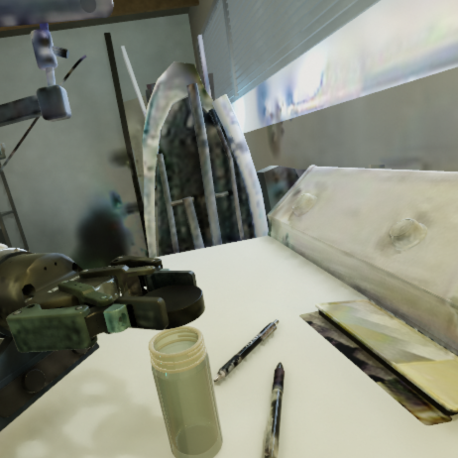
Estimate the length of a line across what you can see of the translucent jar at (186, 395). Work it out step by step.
True size ≈ 4.5 cm
Opposite edges: (159, 400), (214, 390)
Size in the image = √((214 - 159)² + (400 - 390)²) = 56 px
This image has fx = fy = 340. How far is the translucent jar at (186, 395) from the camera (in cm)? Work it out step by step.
Distance from the camera = focal length · true size / size in the image = 340 · 4.5 / 56 = 27.3 cm
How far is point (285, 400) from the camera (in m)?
0.33
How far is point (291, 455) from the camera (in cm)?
27.4
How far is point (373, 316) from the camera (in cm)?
43.9
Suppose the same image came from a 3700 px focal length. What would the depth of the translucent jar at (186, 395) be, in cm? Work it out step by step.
Distance from the camera = focal length · true size / size in the image = 3700 · 4.5 / 56 = 297.3 cm
